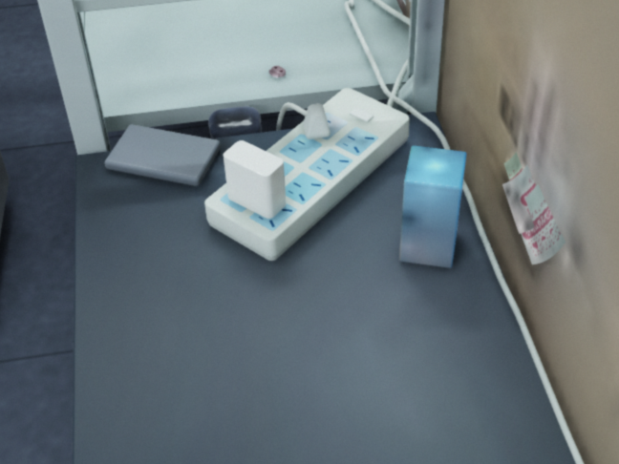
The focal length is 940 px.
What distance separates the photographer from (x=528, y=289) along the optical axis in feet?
2.801

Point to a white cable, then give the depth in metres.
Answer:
(547, 389), 0.797 metres

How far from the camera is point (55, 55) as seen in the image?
949 millimetres

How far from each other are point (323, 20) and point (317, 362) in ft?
1.770

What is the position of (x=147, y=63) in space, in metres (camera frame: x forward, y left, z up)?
(1.148, 0.196, 0.204)

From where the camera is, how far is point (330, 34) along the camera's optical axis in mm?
1183

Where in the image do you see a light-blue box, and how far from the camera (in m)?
[429, 176], 0.838 m

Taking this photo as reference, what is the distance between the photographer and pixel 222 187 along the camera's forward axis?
0.943 m

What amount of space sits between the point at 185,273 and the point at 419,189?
0.240 meters

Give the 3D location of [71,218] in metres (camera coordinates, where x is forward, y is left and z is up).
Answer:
(2.079, 0.523, 0.030)

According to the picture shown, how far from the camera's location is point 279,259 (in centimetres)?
91.5

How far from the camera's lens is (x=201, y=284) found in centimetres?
89.5

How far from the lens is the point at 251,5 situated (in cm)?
123.4

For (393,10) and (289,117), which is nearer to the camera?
(393,10)

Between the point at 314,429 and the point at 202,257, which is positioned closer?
the point at 314,429

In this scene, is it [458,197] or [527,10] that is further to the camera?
[458,197]

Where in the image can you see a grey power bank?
(176, 149)

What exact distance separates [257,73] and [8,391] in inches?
36.96

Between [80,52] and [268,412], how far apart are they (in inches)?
16.40

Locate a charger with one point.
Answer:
(264, 191)

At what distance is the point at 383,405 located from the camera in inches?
31.31

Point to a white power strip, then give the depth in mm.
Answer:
(330, 160), 966 mm
